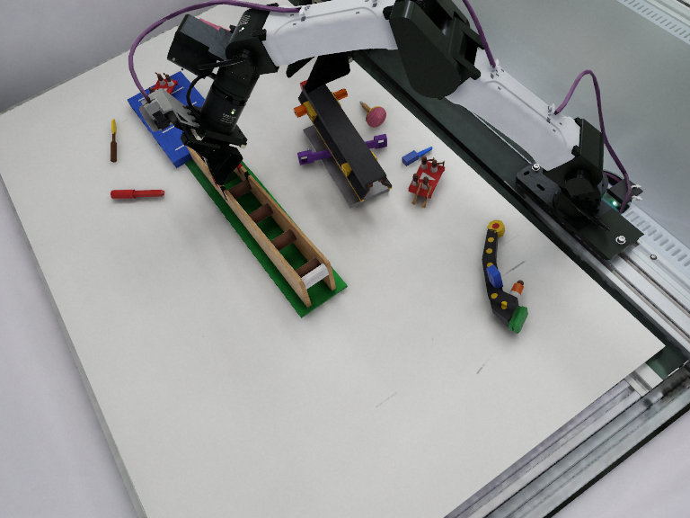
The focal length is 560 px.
- Say the depth of the crew at 425,173.
A: 95.0 centimetres
B: 38.5 centimetres
C: 60.5 centimetres
- A
- Depth of the stern at 510,310 from the viewer?
A: 147.7 centimetres
B: 80.2 centimetres
- B
- what depth is the long black beam at 333,113 at
A: 55.8 centimetres
B: 94.6 centimetres
C: 32.9 centimetres
D: 19.4 centimetres
- B
- How much further from the camera does pixel 8,145 appear to be than pixel 493,73?
A: 17.9 centimetres
B: 26.5 centimetres
C: 58.3 centimetres
D: 39.3 centimetres
- D
- Where along the depth axis is the long channel at 336,153, counting from the camera?
A: 29.5 centimetres
B: 52.6 centimetres
C: 93.8 centimetres
D: 167.2 centimetres
- C
- Compute the depth difference, pixel 461,109 minus pixel 611,280.
A: 40.8 centimetres
B: 19.5 centimetres
C: 85.5 centimetres
- B
- how far away is pixel 195,421 from the camera in this shot
A: 485.7 centimetres
B: 265.4 centimetres
C: 145.0 centimetres
D: 79.3 centimetres
- D
- Depth of pixel 207,502 from the viewer?
A: 214.7 centimetres
B: 366.5 centimetres
C: 73.7 centimetres
D: 125.8 centimetres
- C
